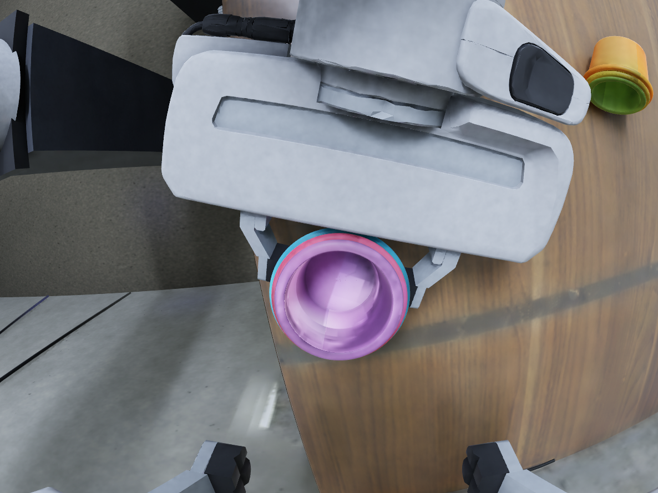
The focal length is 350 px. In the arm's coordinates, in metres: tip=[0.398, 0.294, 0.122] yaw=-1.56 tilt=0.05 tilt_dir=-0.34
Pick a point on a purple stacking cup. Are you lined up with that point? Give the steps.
Purple stacking cup: pixel (354, 279)
Spot straight below the gripper: (353, 355)
Error right in the picture ~ 0.001 m
Error up in the picture ~ 0.030 m
Picture right, in the arm's axes = (cos(yaw), sin(yaw)) = (cos(-1.56), sin(-1.56)) = (0.011, -1.000)
Picture up, in the arm's axes = (-sin(yaw), cos(yaw)) = (1.000, 0.011)
Move = error right * picture right + error up * picture up = 0.001 * (0.011, -1.000) + 0.030 * (1.000, 0.011) = (0.030, -0.001) m
Target = tip + move = (0.398, 0.294) + (0.030, -0.001) = (0.428, 0.293) m
Length of the move = sqrt(0.030**2 + (-0.001)**2) = 0.030 m
Lined up (within 0.02 m)? 0.030 >= 0.02, so no
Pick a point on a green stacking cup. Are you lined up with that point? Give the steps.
Green stacking cup: pixel (603, 89)
Spot straight below the gripper: (353, 355)
Error right in the picture ~ 0.209 m
Error up in the picture ~ 0.170 m
Picture right, in the arm's axes = (cos(yaw), sin(yaw)) = (cos(-1.56), sin(-1.56)) = (0.011, -1.000)
Picture up, in the arm's axes = (-sin(yaw), cos(yaw)) = (1.000, 0.011)
Move = error right * picture right + error up * picture up = 0.209 * (0.011, -1.000) + 0.170 * (1.000, 0.011) = (0.172, -0.207) m
Target = tip + move = (0.398, 0.294) + (0.172, -0.207) = (0.570, 0.087) m
Length of the move = sqrt(0.172**2 + (-0.207)**2) = 0.269 m
Lined up (within 0.02 m)? 0.269 >= 0.02, so no
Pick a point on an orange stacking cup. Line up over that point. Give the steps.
Orange stacking cup: pixel (618, 50)
Spot straight below the gripper: (353, 355)
Error right in the picture ~ 0.198 m
Error up in the picture ~ 0.194 m
Picture right, in the arm's axes = (cos(yaw), sin(yaw)) = (cos(-1.56), sin(-1.56)) = (0.011, -1.000)
Picture up, in the arm's axes = (-sin(yaw), cos(yaw)) = (1.000, 0.011)
Move = error right * picture right + error up * picture up = 0.198 * (0.011, -1.000) + 0.194 * (1.000, 0.011) = (0.196, -0.196) m
Target = tip + move = (0.398, 0.294) + (0.196, -0.196) = (0.594, 0.098) m
Length of the move = sqrt(0.196**2 + (-0.196)**2) = 0.277 m
Lined up before the move (within 0.02 m)? 0.277 >= 0.02, so no
